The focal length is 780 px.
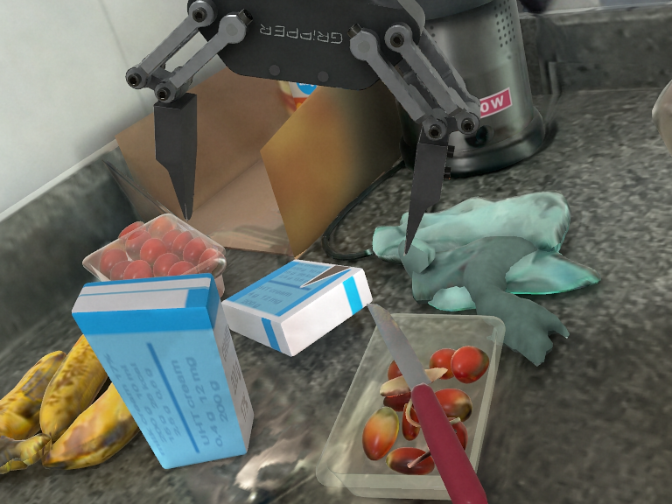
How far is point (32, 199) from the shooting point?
71.1 centimetres

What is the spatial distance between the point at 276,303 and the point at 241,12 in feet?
0.977

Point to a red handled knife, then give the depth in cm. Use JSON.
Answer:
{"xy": [438, 430], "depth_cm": 42.2}

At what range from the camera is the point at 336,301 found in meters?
0.552

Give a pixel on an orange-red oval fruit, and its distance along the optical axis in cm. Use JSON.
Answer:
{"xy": [374, 431], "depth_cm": 46.5}

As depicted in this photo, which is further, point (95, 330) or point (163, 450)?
point (163, 450)

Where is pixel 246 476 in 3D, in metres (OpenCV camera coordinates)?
(-0.057, 0.142, 0.491)

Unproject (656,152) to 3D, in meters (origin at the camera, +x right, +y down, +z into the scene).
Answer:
(0.293, -0.091, 0.711)

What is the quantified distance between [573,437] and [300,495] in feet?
0.538

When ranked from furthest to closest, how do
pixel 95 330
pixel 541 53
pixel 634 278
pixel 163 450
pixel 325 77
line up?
pixel 541 53, pixel 634 278, pixel 163 450, pixel 95 330, pixel 325 77

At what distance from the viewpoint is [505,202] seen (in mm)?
626

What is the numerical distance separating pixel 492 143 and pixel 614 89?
193 millimetres

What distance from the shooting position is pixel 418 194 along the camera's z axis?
33.3 centimetres

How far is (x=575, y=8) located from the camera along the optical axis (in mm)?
843

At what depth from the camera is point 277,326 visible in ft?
1.741

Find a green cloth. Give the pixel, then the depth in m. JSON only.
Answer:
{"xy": [457, 268], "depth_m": 0.582}

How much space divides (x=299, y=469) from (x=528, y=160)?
41.7 cm

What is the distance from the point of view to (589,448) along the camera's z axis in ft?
1.442

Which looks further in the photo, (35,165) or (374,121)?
(374,121)

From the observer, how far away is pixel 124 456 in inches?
21.19
